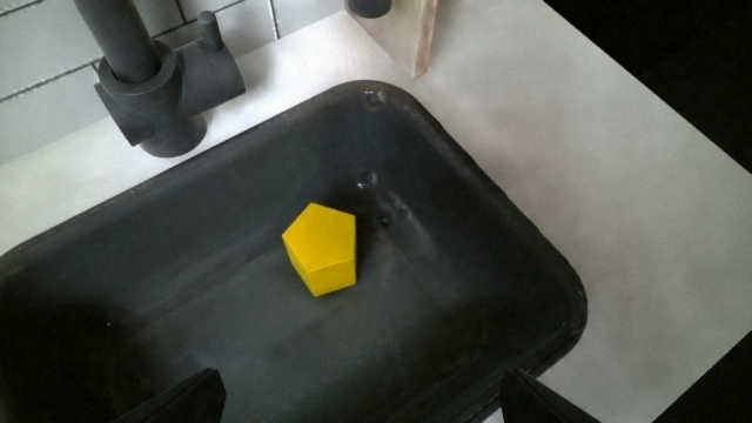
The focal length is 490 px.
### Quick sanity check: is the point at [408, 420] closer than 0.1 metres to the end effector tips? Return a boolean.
False

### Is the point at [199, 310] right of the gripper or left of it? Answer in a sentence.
Measured against the claw, the point at [199, 310] lies left.

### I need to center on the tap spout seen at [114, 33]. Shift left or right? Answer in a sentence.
To center on the tap spout seen at [114, 33], the arm must translate left.

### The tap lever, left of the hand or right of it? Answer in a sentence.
The tap lever lies to the gripper's left.

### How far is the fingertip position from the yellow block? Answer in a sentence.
The gap from the gripper tips to the yellow block is around 0.144 metres.

